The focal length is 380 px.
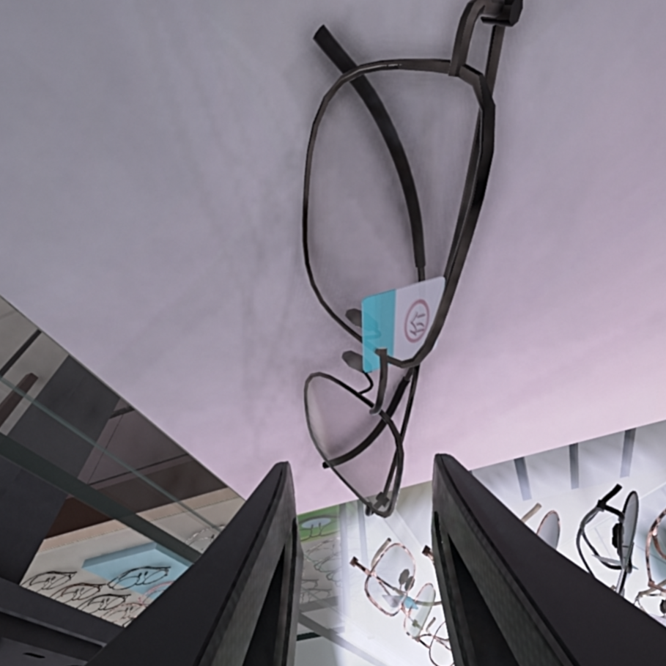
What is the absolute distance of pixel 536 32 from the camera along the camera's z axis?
0.06m

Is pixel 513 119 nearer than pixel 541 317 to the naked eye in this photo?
Yes

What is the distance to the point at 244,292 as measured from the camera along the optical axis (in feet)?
0.31

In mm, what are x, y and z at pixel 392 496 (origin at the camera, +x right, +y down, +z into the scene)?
(16, 45, 103)

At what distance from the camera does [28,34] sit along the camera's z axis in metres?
0.06

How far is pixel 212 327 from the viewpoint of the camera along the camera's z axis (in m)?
0.10

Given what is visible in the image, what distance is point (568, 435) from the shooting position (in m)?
0.14

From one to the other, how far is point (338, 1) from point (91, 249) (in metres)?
0.07

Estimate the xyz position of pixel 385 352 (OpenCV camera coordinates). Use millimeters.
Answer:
(11, 4, 78)

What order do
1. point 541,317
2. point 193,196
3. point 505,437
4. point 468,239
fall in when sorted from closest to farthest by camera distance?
point 468,239 < point 193,196 < point 541,317 < point 505,437

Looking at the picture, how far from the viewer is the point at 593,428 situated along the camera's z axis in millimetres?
133

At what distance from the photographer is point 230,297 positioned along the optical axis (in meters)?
0.10

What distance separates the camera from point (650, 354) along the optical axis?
0.363 feet

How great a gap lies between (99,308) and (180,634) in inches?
3.04

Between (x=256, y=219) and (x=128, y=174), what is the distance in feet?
0.08

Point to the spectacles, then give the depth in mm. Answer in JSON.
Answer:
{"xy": [369, 228], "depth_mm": 66}

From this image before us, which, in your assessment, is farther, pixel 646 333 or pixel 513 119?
pixel 646 333
